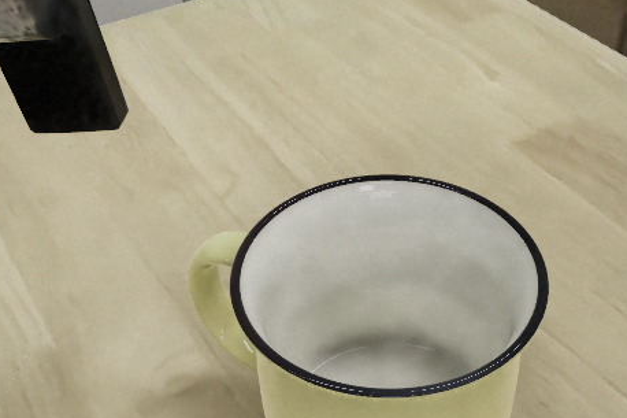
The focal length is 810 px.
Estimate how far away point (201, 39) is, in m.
0.53
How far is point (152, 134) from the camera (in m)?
0.46
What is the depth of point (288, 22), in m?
0.55
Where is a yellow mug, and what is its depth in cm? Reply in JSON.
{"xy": [405, 373], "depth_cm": 31.6}
